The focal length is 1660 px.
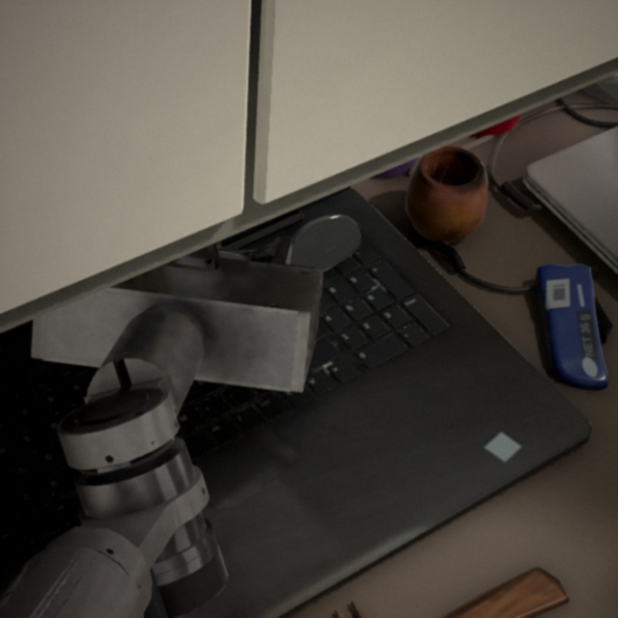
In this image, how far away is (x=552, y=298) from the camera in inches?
43.15

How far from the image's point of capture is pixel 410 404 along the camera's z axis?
103.1 centimetres

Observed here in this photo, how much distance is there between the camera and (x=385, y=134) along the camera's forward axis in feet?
1.889

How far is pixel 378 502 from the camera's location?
3.213 ft

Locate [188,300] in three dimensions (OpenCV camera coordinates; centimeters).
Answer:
(-6.1, -0.4, 84.3)

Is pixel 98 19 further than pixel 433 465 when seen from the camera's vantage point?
No

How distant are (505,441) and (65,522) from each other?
27.1 centimetres

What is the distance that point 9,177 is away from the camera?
485 millimetres

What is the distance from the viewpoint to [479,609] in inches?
37.03

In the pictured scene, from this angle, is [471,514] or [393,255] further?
[393,255]

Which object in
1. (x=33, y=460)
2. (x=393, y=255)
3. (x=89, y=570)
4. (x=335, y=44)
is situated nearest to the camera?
(x=335, y=44)

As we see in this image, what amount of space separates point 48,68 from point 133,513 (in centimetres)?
28.6

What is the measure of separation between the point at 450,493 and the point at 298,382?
17.8cm

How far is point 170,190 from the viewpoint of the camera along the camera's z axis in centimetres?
53.0

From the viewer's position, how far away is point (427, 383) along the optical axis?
1043mm

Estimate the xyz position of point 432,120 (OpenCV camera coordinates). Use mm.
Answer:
(44, -67, 586)

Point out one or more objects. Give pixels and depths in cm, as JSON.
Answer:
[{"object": "small brown wooden pot", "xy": [439, 179], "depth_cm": 115.2}]

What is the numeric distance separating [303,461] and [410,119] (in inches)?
17.65
